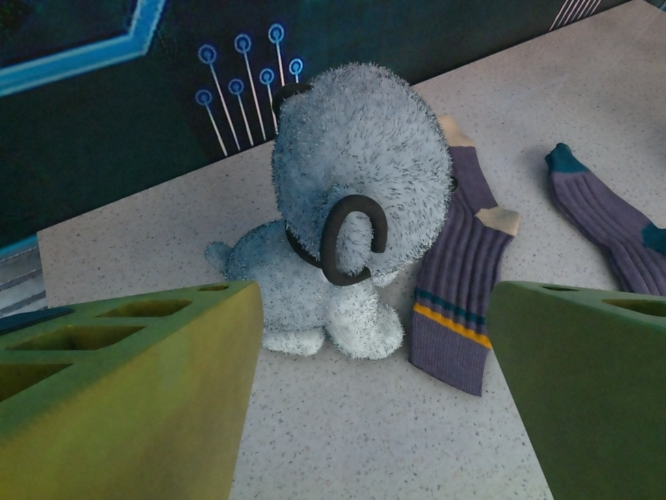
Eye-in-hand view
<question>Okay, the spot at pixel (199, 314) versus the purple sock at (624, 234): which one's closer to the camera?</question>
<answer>the spot at pixel (199, 314)</answer>
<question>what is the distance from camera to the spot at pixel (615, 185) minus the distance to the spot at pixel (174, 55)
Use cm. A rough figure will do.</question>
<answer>11 centimetres</answer>
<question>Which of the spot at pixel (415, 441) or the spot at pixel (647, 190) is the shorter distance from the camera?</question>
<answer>the spot at pixel (415, 441)</answer>
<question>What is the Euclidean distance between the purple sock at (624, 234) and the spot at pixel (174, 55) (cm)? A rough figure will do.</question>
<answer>50 centimetres</answer>
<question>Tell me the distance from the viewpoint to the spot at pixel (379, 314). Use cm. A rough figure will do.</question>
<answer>27 centimetres</answer>
